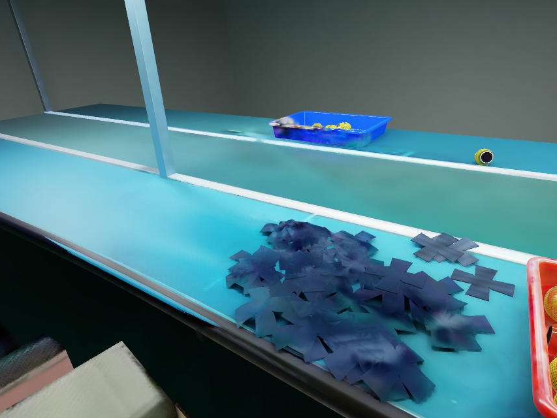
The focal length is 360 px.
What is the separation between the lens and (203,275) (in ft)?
2.330

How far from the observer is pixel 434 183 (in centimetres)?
105.7

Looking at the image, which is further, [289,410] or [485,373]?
[289,410]

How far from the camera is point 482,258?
696 millimetres

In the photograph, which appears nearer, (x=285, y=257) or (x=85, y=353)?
(x=285, y=257)

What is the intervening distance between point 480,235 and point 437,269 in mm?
182

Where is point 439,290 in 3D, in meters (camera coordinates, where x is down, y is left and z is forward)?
(0.139, -0.275, 0.606)

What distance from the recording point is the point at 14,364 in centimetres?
100.1

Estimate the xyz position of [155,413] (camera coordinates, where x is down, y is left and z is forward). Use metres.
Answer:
(0.411, 0.248, 0.733)

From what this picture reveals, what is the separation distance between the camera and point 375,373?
0.456 meters

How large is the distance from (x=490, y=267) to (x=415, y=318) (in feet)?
0.812

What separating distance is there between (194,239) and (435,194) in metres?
0.654

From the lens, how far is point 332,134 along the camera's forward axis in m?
1.480

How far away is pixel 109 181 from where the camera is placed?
4.095 feet

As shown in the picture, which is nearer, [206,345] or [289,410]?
[289,410]

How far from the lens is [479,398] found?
17.05 inches

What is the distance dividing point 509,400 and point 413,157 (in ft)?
3.230
